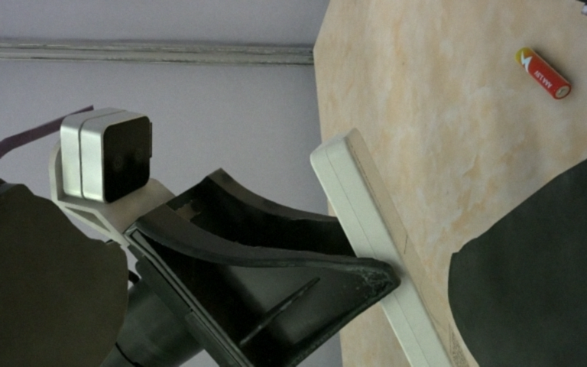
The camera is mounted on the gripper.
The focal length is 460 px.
Can you tell how far the white remote control at column 419, row 297 is from the camera?
A) 42 mm
B) 71 mm
C) 121 mm
D) 206 mm
Answer: D)
Can you tell how far the red battery at column 523, row 56 is from the camera?
A) 435 mm
B) 1125 mm
C) 699 mm
D) 270 mm
Answer: D)
Can you tell how far the point at column 244, row 342 is from the camera?
A) 212 mm
B) 415 mm
Answer: A)
Can you tell how far the point at column 364, row 258 is from the camera?
A) 105 mm
B) 207 mm
Answer: B)
Can you tell how far the point at column 46, row 306 is from the camera?
A) 30 mm
B) 7 mm
C) 64 mm
D) 14 mm
Answer: C)
Can you tell how far the point at column 450, row 336 is from the camera?
A) 229 mm
B) 1016 mm
C) 482 mm
D) 109 mm
Answer: A)
